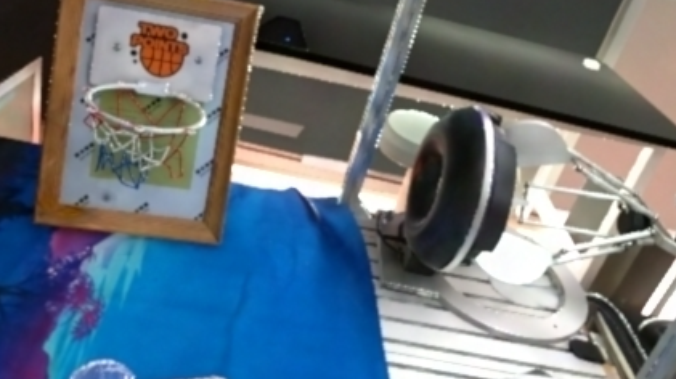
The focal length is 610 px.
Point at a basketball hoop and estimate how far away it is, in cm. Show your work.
Pixel: (138, 110)
Opposite edges: (48, 95), (238, 129)
Size in pixels = √((238 - 48)² + (129 - 95)²) = 193 px
True size ≈ 25.8 cm
Distance = focal length · true size / size in pixels = 610 · 25.8 / 193 = 81.5 cm
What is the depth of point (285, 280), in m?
0.866
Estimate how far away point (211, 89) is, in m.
0.847
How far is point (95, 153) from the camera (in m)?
0.847
